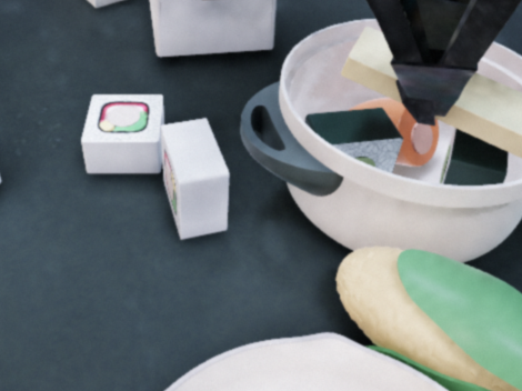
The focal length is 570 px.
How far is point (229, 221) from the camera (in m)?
0.254
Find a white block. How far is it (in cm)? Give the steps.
Position in the image: (132, 119)
Opposite edges: (122, 94), (122, 173)
Span in pixels = 173 − 94 = 79 px
Physical span ≈ 4.1 cm
Depth = focal length × physical span ÷ span in pixels = 570 × 4.1 ÷ 79 = 29.6 cm
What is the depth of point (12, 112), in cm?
31.4
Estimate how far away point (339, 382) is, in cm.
18.1
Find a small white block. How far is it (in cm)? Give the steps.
Position in the image: (189, 173)
Opposite edges: (185, 121), (207, 234)
Span in pixels = √((207 − 185)² + (234 − 121)²) = 115 px
Physical span ≈ 5.0 cm
Depth = focal length × physical span ÷ span in pixels = 570 × 5.0 ÷ 115 = 24.8 cm
